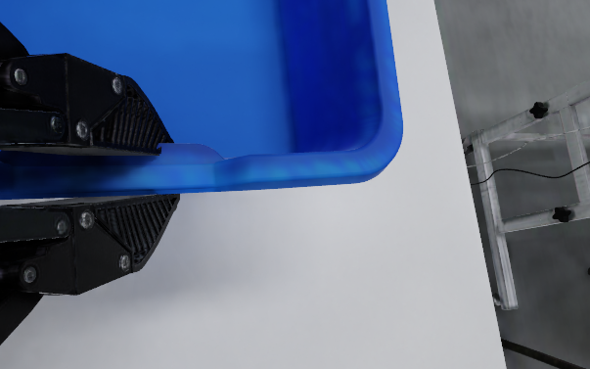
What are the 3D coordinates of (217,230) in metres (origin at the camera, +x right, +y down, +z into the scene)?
(-0.057, 0.035, 0.351)

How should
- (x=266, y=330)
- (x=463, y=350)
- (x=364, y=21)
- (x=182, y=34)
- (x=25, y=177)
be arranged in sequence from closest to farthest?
(x=25, y=177) → (x=364, y=21) → (x=182, y=34) → (x=266, y=330) → (x=463, y=350)

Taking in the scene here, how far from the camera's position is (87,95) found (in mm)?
133

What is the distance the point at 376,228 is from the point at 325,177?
0.721ft

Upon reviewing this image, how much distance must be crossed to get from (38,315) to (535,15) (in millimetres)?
1883

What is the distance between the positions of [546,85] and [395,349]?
61.80 inches

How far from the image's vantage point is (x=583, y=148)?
101.7 cm

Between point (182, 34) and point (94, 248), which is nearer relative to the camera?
point (94, 248)

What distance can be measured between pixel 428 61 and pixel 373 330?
268mm

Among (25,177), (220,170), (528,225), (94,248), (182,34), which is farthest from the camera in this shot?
(528,225)

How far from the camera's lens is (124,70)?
248 mm

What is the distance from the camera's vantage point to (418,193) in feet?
1.372

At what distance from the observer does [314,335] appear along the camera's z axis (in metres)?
0.357

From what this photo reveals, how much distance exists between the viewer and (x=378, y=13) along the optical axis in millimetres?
215

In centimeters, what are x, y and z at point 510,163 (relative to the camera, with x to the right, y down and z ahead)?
(71.2, -6.8, 147.1)

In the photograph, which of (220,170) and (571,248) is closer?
(220,170)

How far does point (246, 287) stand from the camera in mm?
348

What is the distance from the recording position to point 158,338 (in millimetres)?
321

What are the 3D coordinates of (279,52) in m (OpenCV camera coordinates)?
(-0.009, -0.079, 0.281)

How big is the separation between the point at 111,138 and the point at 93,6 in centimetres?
13.9

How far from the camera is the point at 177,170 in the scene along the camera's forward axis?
0.178 m

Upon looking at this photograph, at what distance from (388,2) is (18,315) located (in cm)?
43.5

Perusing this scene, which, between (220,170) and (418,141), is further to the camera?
(418,141)
